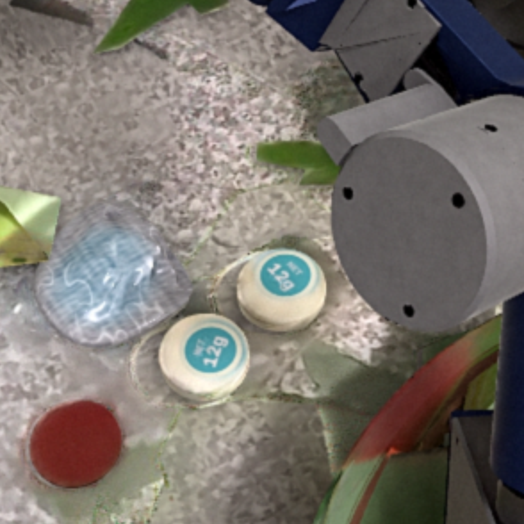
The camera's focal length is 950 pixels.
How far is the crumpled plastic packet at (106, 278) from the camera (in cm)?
79.6
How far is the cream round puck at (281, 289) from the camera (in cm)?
75.6
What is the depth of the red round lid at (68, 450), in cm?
73.5
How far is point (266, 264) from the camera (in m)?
0.76
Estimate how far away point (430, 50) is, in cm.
28.1
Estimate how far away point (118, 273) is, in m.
0.77
